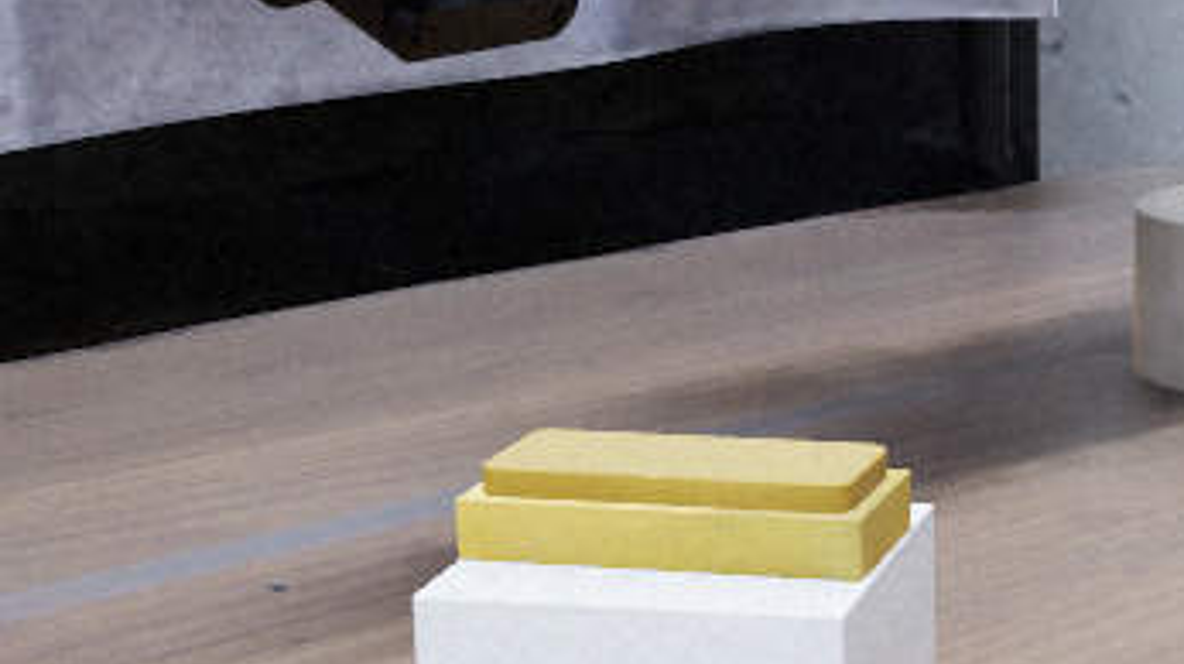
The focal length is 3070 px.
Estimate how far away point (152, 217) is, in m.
1.019
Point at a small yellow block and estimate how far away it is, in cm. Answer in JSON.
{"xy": [703, 498], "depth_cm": 46.0}
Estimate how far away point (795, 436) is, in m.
0.841
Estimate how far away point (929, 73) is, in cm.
128.2
